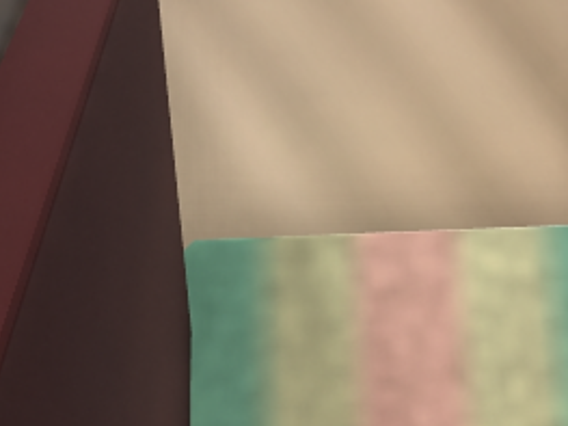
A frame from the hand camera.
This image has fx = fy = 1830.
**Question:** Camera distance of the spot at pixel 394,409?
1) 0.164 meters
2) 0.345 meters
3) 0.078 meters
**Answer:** 3

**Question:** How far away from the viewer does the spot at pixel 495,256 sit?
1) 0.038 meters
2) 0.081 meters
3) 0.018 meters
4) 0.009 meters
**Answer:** 2

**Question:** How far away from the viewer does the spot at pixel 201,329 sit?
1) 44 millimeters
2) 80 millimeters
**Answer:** 2

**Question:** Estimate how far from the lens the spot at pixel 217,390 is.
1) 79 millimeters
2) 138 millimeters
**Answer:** 1

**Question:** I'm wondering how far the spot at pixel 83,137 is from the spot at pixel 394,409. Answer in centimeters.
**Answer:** 2.9 centimeters

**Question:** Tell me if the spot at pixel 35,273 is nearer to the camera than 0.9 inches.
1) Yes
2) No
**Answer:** 2

